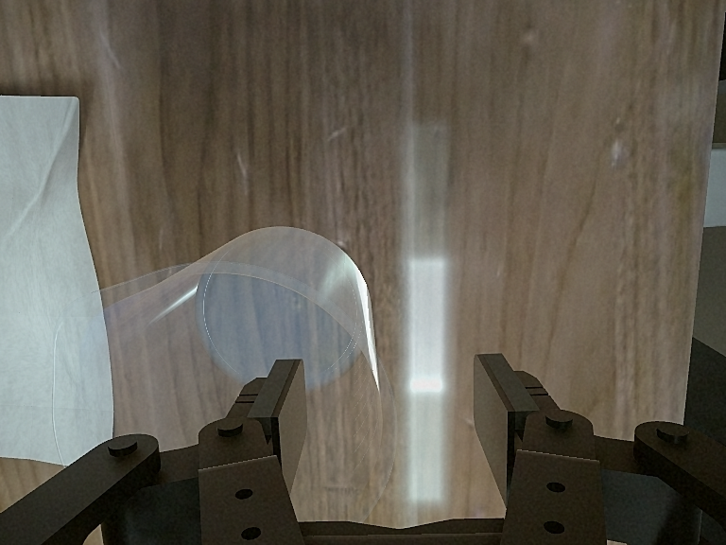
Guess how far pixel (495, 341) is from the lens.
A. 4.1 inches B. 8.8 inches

B

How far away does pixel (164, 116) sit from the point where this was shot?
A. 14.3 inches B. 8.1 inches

B

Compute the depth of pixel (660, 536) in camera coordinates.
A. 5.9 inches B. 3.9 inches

B

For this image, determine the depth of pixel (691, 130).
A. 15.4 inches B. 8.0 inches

B

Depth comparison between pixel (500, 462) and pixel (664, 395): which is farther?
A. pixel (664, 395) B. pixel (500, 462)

A

